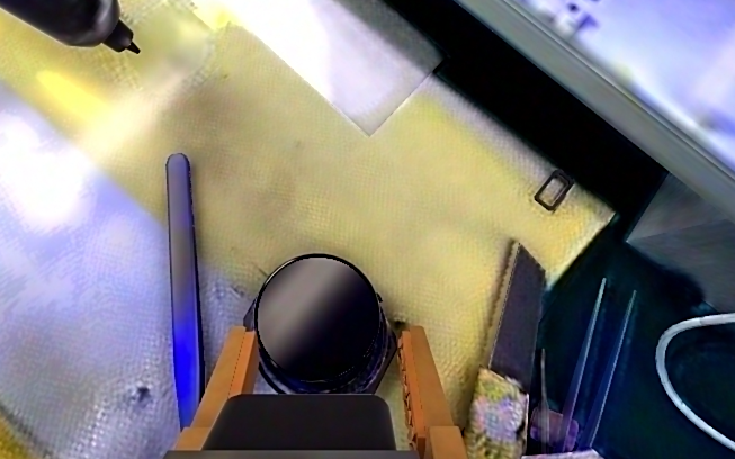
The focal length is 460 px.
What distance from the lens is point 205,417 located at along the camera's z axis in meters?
0.111

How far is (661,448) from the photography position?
180 mm

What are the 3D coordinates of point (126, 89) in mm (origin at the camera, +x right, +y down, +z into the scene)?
(-103, -60, 190)

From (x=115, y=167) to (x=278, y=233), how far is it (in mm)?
73

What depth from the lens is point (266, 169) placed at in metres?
0.188

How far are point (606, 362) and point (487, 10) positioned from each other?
13.7cm

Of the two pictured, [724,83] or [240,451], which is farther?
[724,83]

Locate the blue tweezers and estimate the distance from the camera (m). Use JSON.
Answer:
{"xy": [185, 257], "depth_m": 0.175}

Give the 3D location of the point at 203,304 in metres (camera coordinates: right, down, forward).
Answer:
(-0.064, 0.028, 0.178)

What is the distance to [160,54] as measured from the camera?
0.636 feet

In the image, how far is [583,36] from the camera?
4.81 inches

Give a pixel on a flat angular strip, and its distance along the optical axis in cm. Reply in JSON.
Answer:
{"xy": [504, 419], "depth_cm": 17.0}

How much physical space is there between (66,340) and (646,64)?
0.211 m

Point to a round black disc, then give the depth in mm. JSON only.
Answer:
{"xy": [303, 306], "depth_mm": 162}

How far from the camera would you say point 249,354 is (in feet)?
0.420

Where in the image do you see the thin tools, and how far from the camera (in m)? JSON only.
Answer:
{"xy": [595, 410], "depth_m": 0.177}

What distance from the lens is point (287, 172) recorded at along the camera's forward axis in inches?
7.41

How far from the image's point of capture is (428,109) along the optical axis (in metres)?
0.196

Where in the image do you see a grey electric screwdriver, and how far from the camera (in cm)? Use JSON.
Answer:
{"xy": [79, 7], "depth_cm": 13.3}

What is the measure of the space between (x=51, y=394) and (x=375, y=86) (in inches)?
6.84

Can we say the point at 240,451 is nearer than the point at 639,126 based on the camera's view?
Yes

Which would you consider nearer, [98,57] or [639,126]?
[639,126]
